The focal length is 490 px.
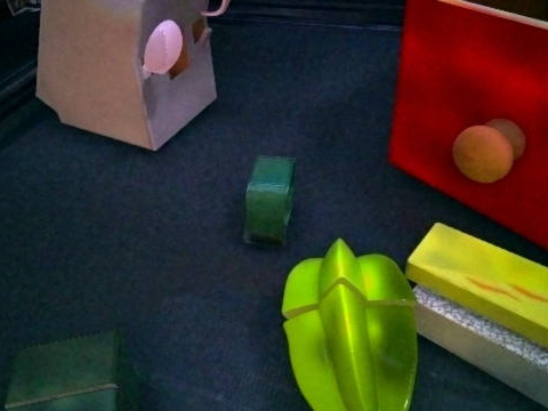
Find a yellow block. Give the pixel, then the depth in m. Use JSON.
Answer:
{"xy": [474, 281], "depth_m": 0.186}

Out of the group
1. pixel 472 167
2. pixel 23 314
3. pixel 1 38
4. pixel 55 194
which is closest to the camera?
pixel 472 167

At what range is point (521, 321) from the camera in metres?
0.18

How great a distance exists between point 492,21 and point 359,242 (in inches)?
4.50

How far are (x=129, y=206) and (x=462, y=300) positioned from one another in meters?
0.19

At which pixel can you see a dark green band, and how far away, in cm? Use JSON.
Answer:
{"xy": [273, 172], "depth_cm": 24.3}

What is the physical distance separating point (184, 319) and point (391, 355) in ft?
0.32

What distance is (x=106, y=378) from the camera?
0.525ft

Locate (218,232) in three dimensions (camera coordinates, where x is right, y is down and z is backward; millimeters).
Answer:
(-30, 14, -261)

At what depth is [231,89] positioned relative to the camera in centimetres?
37.5

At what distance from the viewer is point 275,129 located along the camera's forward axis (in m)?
0.33

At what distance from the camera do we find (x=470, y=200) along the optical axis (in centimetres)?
24.4

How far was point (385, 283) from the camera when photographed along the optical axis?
7.28 inches

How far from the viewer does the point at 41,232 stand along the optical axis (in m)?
0.27

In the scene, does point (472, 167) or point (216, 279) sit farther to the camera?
point (216, 279)

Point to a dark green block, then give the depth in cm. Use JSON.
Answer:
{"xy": [34, 378], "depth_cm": 16.2}

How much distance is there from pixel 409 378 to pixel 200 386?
0.274 ft

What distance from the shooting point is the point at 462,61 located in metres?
0.21

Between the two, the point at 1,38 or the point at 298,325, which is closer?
the point at 298,325

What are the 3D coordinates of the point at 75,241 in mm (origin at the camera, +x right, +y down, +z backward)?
(-109, 20, -263)
